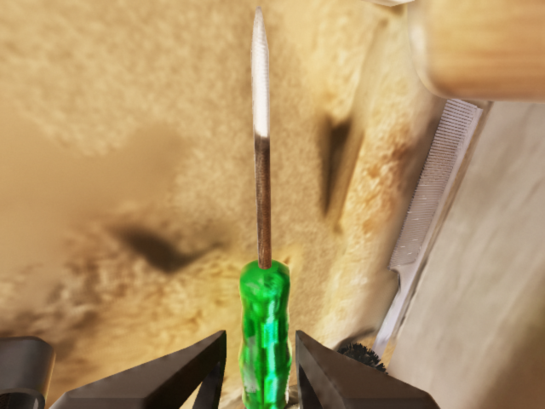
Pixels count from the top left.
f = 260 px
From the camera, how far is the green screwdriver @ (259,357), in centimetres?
12.1

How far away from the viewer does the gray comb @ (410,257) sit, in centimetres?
19.7

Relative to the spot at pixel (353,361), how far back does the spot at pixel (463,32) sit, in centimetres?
2.7

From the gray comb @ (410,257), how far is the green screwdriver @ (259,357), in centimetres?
13.7

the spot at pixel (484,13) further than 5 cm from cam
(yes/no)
Yes

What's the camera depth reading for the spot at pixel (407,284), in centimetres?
20.7

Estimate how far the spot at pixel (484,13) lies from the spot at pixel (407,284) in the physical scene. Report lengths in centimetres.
17.7

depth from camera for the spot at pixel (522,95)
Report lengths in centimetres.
11.0

